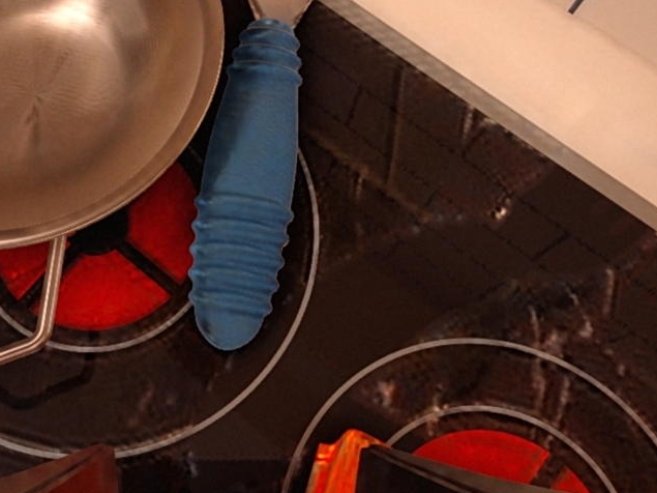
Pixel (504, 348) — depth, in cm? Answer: 19.0 centimetres.
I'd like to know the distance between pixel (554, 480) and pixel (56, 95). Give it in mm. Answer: 148 millimetres.
